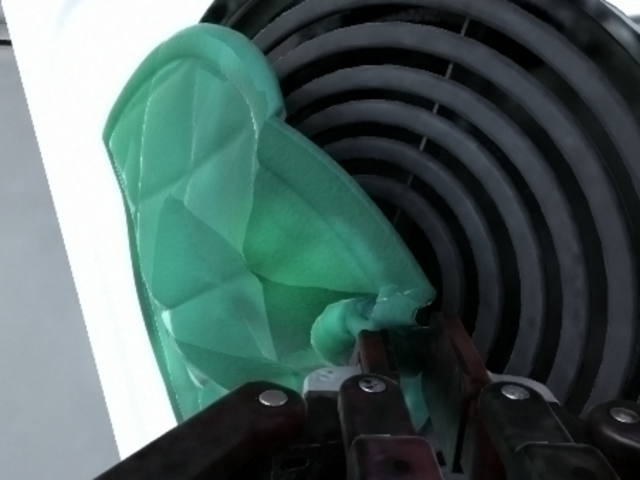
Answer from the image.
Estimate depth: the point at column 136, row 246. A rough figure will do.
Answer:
31 cm.
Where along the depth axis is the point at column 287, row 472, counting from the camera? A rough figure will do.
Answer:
11 cm.
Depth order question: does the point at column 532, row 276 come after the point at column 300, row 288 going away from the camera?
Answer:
Yes.
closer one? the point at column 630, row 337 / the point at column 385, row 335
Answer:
The point at column 385, row 335.
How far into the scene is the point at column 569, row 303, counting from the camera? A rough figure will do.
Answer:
19 cm.
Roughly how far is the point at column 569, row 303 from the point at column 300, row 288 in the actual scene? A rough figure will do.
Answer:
8 cm.
